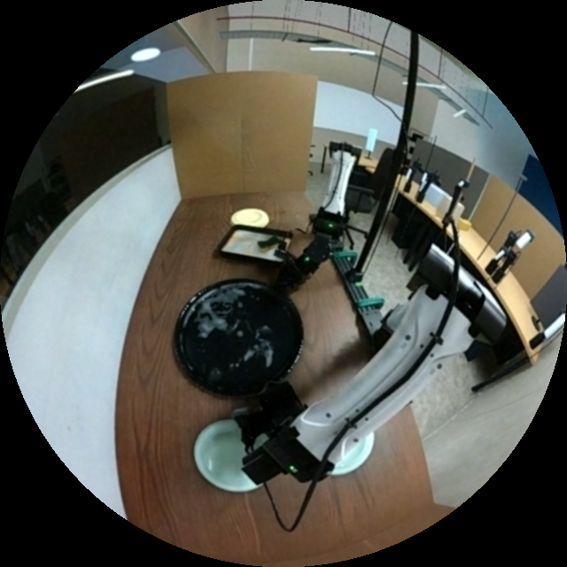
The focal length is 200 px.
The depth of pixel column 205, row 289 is 57.9 centimetres.
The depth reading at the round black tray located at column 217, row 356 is 46.2 centimetres.
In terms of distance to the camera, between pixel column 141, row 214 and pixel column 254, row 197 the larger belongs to pixel column 254, row 197.
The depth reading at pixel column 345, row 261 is 71.2 centimetres.
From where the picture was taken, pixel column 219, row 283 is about 59.9 centimetres away.
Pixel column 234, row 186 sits 108.4 centimetres from the camera.
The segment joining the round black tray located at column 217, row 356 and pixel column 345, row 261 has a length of 54.9 centimetres.
